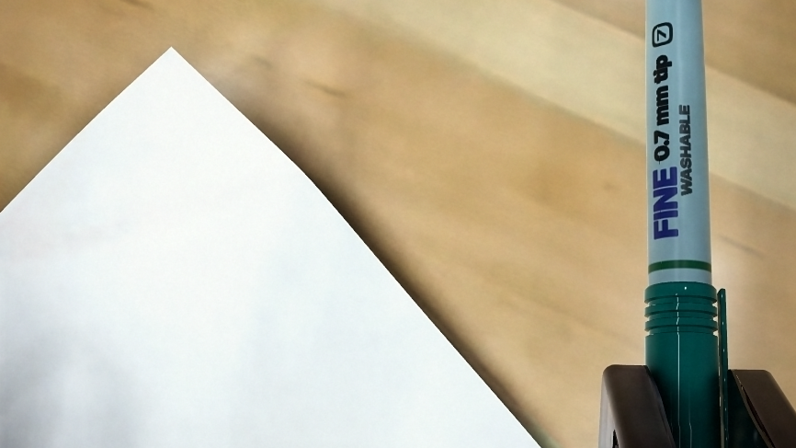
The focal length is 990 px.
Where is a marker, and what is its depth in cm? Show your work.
Position in the image: (687, 233)
Opposite edges: (646, 125), (706, 123)
Apparent size = √((706 − 646)² + (125 − 123)²) = 60 px
Actual size ≈ 1.0 cm
Distance = focal length × actual size ÷ apparent size = 990 × 1.0 ÷ 60 = 16.5 cm
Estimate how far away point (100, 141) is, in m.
0.244
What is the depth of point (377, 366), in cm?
24.9
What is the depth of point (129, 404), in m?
0.254
